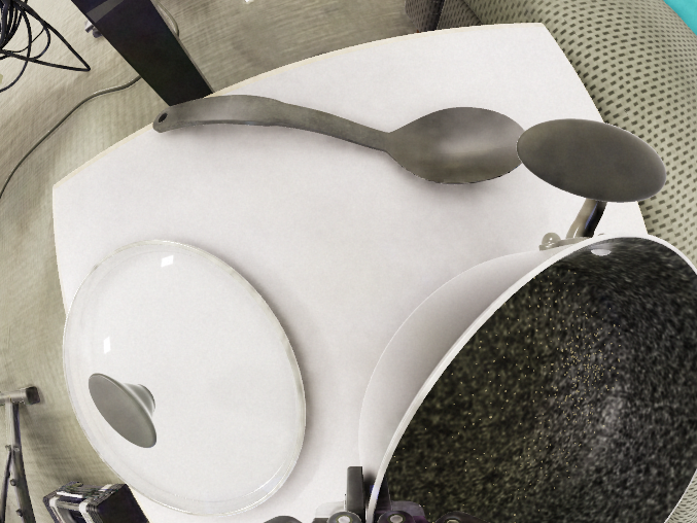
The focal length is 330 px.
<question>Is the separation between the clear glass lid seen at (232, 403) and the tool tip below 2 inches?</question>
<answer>Nope.</answer>
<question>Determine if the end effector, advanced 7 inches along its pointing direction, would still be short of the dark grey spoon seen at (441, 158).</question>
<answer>Nope.</answer>
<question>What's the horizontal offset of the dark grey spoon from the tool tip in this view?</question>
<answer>About 2.3 inches to the right.</answer>
